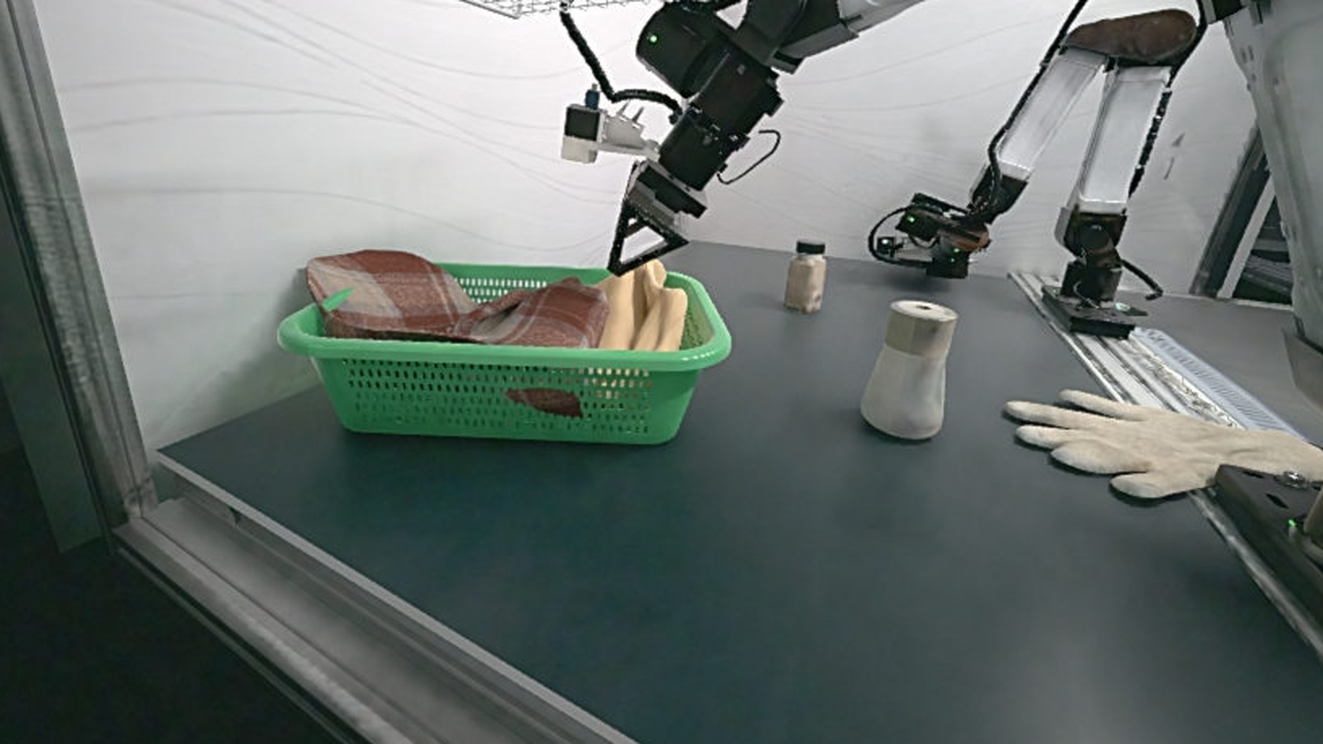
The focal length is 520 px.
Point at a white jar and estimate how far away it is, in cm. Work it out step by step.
Position in the image: (895, 406)
Edge pixels: (896, 435), (913, 355)
Size in the image = sqrt((913 - 896)**2 + (435 - 355)**2) = 82 px
Physical size ~ 7.5 cm
Depth = focal length * physical size / size in the image = 520 * 7.5 / 82 = 47.6 cm
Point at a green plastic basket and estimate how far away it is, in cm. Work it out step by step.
Position in the image: (676, 375)
Edge pixels: (326, 388), (729, 351)
Size in the image = sqrt((729 - 326)**2 + (388 - 351)**2) = 405 px
Physical size ~ 32.6 cm
Depth = focal length * physical size / size in the image = 520 * 32.6 / 405 = 41.9 cm
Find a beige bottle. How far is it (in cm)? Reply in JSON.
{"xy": [811, 279], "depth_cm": 77.1}
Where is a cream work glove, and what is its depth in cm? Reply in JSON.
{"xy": [1150, 449], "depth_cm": 43.5}
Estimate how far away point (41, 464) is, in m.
0.39
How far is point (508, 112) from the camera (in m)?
0.74
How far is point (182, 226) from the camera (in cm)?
42.8
